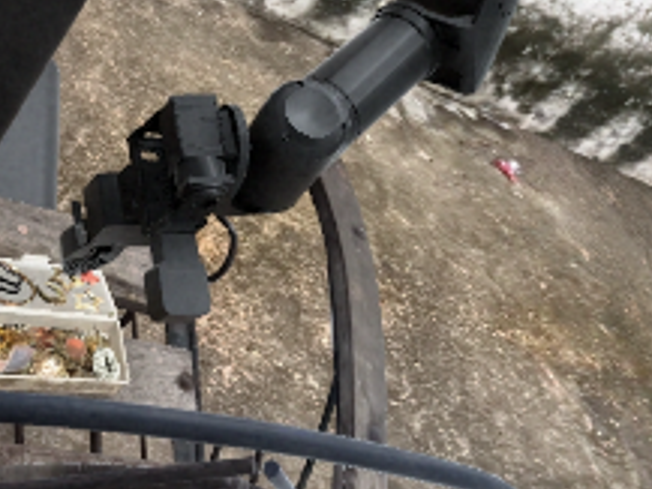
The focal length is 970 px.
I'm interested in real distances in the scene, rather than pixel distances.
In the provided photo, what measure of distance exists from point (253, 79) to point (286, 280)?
542mm

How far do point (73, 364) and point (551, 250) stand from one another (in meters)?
1.84

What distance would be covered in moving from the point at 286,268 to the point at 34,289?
39.48 inches

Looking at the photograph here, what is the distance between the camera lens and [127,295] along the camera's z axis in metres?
1.05

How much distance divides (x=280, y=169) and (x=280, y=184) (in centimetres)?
2.4

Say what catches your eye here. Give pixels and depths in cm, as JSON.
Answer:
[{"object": "white plastic jewellery box", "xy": [40, 316], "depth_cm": 93.9}]

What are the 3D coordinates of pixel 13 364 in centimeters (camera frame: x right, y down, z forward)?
(-29.0, 11.1, 89.7)

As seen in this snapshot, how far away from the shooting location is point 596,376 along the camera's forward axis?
2397 millimetres

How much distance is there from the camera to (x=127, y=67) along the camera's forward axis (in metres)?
1.97

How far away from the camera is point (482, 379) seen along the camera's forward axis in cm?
212.6

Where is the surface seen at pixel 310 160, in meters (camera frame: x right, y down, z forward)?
(-0.013, -0.071, 0.809)

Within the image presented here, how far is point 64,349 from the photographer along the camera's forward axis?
3.115 ft

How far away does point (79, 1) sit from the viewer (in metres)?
0.97

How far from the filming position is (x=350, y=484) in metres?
0.83

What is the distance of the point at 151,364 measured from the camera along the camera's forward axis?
1018 millimetres
